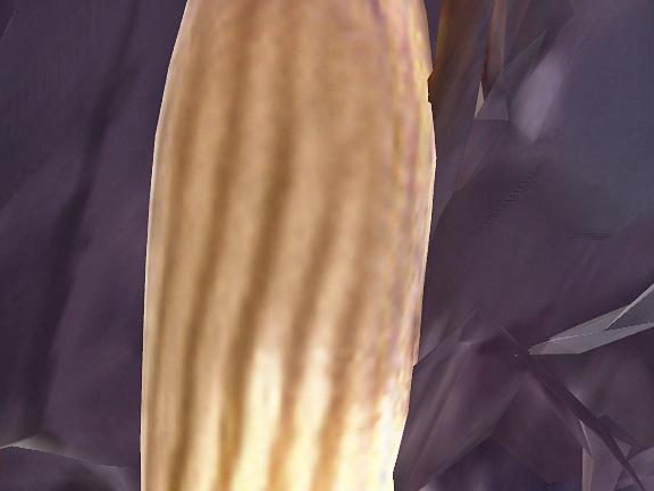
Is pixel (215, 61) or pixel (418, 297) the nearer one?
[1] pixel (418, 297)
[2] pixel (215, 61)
[2]
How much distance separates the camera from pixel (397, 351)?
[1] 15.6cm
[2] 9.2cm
[1]
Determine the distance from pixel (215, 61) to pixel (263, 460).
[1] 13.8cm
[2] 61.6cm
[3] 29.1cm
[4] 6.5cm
[4]
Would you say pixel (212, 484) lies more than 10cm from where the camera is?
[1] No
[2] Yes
[2]
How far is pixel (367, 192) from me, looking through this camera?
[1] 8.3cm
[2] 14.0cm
[2]
